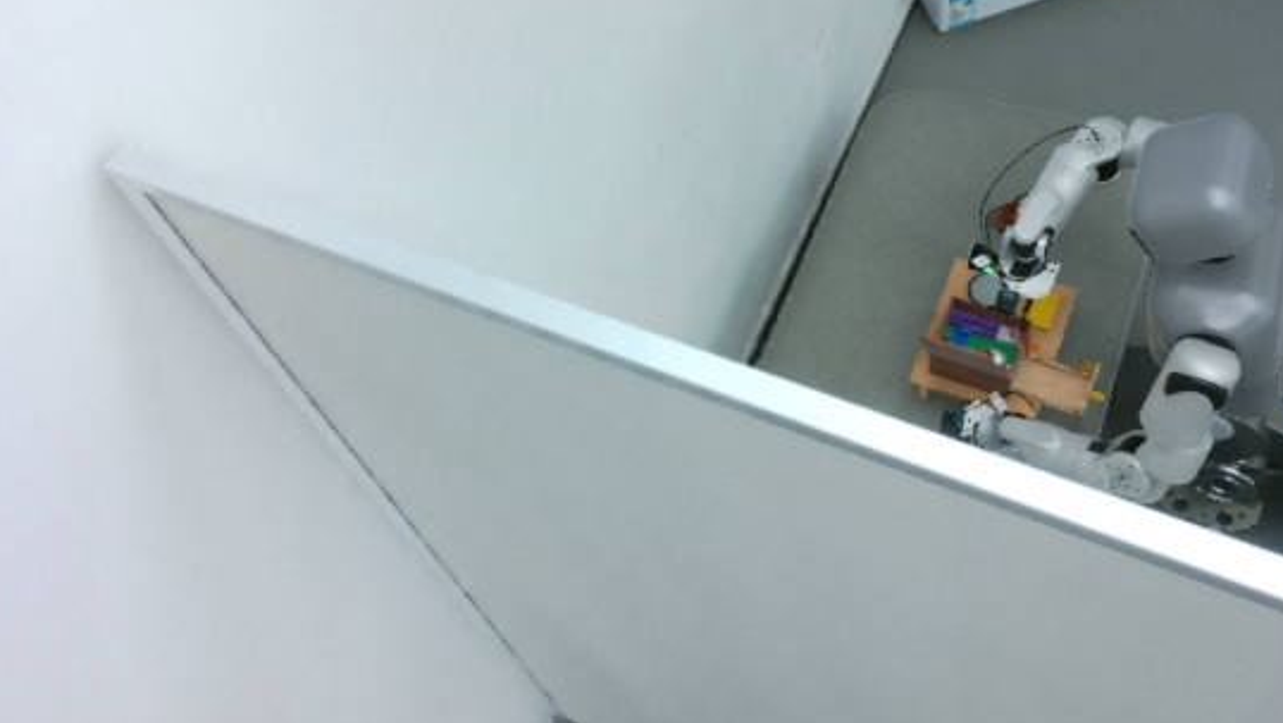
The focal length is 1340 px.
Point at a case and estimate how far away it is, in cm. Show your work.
Position in the image: (974, 354)
Opposite edges: (934, 331), (1092, 384)
Apparent size = √((1092 − 934)² + (384 − 331)²) = 167 px
Real size ≈ 25.7 cm
Depth = focal length × real size ÷ apparent size = 1340 × 25.7 ÷ 167 = 206.2 cm
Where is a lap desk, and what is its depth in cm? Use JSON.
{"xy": [1062, 313], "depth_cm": 218.8}
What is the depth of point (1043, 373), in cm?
212.6
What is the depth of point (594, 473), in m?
1.055
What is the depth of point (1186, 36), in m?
3.039
